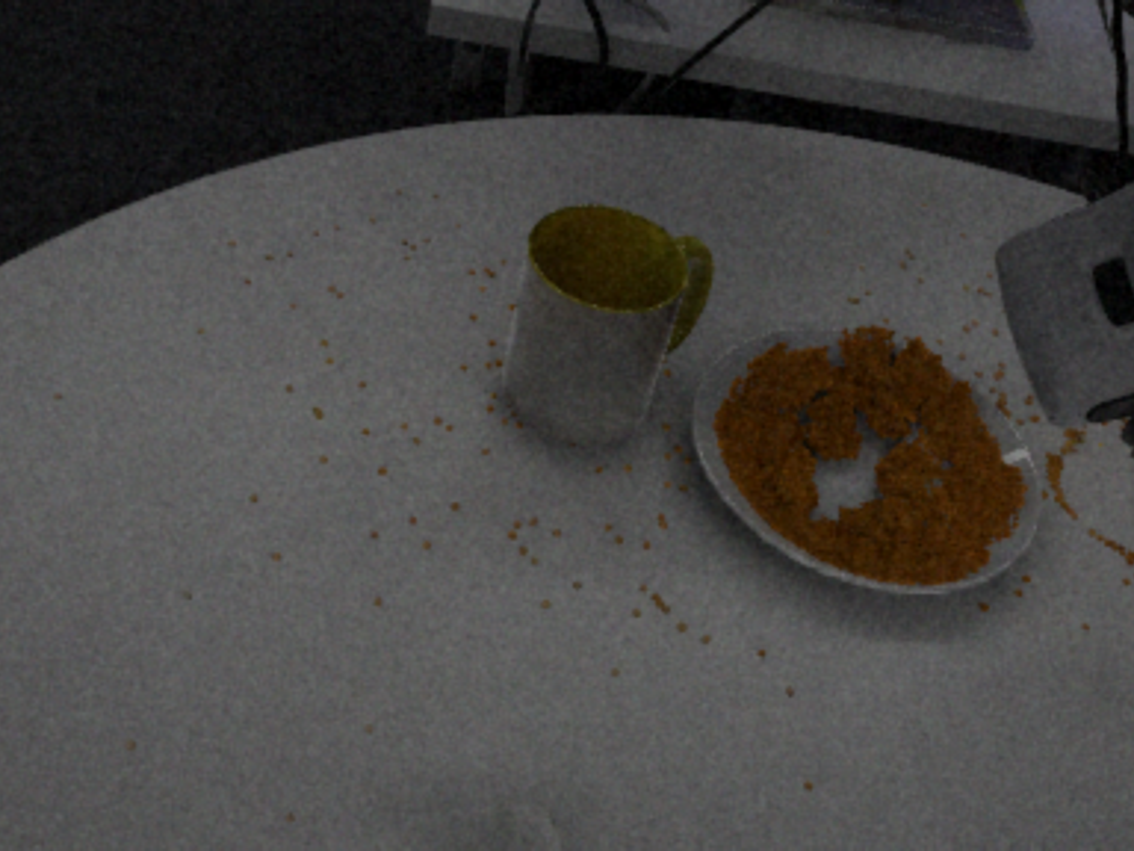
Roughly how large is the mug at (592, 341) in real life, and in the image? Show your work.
Actual size ≈ 12.2 cm
Edges: (560, 439), (636, 213)
Size in pixels = √((636 - 560)² + (439 - 213)²) = 238 px
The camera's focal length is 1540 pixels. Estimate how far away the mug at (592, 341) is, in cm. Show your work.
Depth = focal length × actual size / size in pixels = 1540 × 12.2 / 238 = 78.9 cm
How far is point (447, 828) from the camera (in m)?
0.638
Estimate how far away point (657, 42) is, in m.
1.044
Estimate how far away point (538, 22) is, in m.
1.038
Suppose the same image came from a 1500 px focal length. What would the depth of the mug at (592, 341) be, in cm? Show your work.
Depth = focal length × actual size / size in pixels = 1500 × 12.2 / 238 = 76.9 cm
